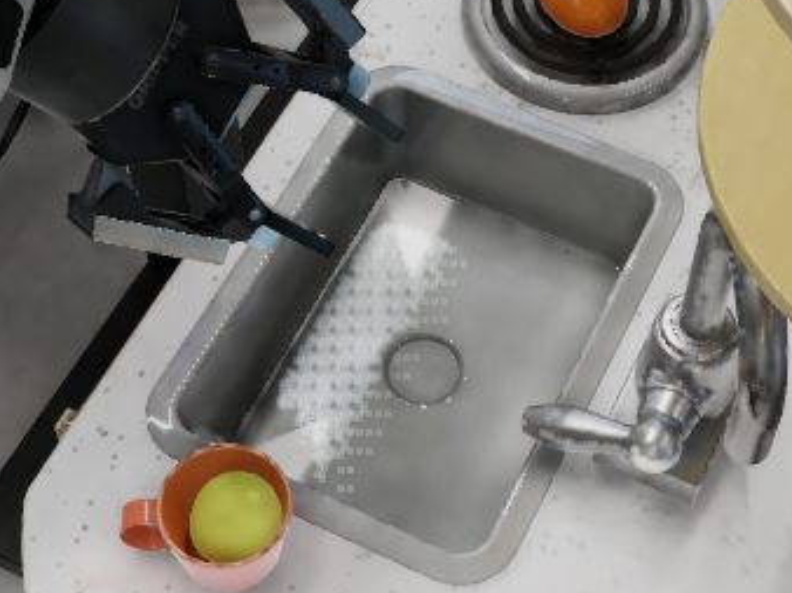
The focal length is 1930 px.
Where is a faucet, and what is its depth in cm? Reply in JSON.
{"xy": [743, 444], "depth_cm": 74.7}
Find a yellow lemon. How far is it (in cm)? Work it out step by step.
Pixel: (237, 514)
Endpoints: (190, 516), (280, 516)
Size in the image = 280 − 190 = 90 px
Actual size ≈ 3.8 cm
Depth = focal length × actual size ÷ size in the image = 1930 × 3.8 ÷ 90 = 81.5 cm
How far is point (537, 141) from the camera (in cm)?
99.5
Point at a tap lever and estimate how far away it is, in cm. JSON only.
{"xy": [554, 423], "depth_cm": 86.1}
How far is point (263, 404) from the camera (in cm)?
97.2
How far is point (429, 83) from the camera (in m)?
1.013
